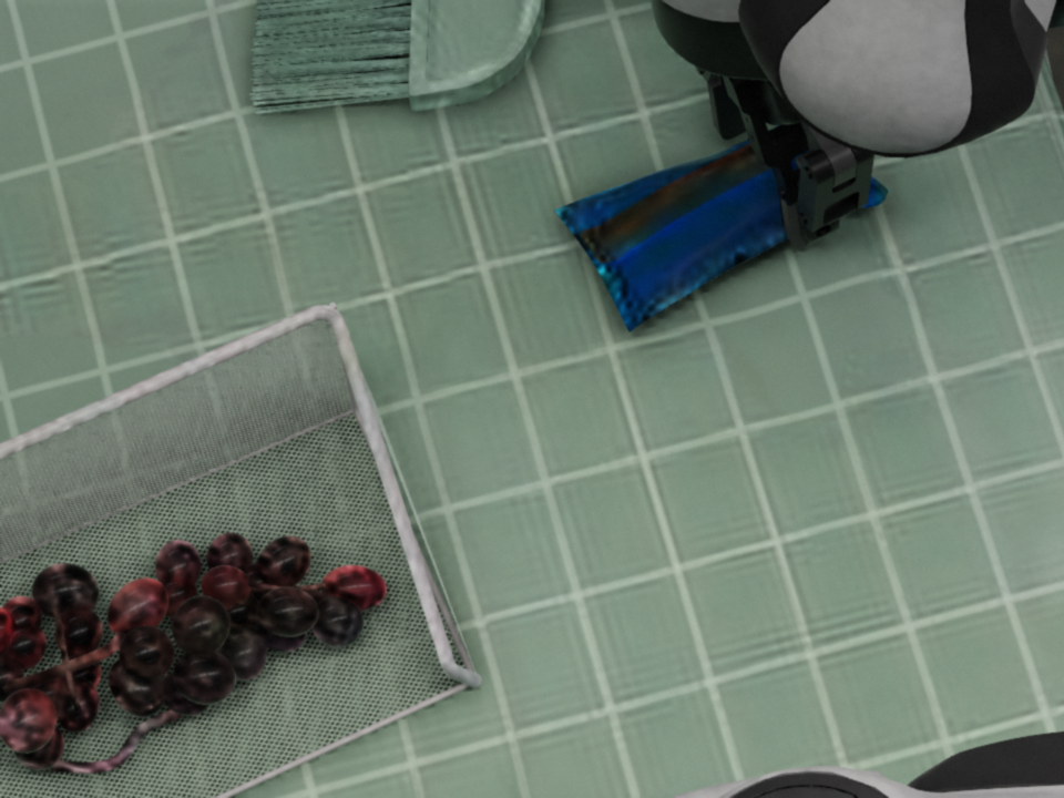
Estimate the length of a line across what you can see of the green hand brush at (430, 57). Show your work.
Physical size ≈ 11.1 cm
Endpoints: (252, 57), (528, 57)
Size in the image = 528 − 252 = 276 px
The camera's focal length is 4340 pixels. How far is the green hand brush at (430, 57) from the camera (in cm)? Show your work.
Depth = focal length × physical size ÷ size in the image = 4340 × 11.1 ÷ 276 = 174.5 cm
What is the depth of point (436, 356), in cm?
169.4
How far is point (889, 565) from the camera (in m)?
1.65
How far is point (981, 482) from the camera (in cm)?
166.5
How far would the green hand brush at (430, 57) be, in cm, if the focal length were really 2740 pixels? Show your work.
Depth = focal length × physical size ÷ size in the image = 2740 × 11.1 ÷ 276 = 110.2 cm
